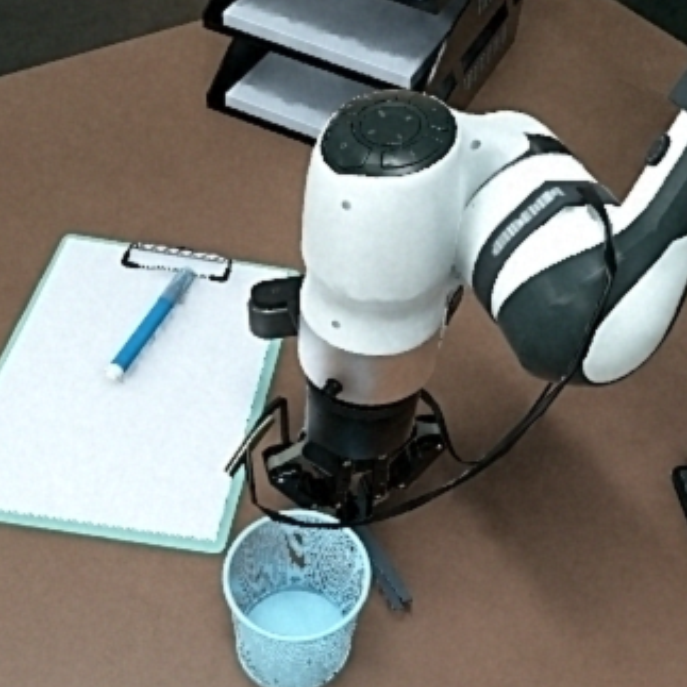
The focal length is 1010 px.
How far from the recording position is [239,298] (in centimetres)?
94.8

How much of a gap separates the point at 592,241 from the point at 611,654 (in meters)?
0.37

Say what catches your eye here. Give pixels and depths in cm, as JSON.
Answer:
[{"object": "light blue mesh cup", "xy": [283, 622], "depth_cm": 74.1}]

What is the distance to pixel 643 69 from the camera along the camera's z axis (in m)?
1.27

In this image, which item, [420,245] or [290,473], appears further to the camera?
[290,473]

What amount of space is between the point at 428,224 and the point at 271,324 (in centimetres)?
20.5

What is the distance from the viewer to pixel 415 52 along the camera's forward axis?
1.03 metres

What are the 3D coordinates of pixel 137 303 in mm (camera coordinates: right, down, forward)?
(-183, -37, 937)

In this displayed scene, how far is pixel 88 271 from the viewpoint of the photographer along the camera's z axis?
3.150 ft

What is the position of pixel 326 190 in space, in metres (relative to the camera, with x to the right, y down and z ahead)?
(-0.007, -0.079, 0.524)

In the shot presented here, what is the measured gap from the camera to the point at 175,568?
76.9 centimetres

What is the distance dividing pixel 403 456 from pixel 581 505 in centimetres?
17.0

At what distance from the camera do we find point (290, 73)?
3.829ft

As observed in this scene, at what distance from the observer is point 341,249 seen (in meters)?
0.54

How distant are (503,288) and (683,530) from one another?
1.243 ft

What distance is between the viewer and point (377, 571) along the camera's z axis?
757 millimetres
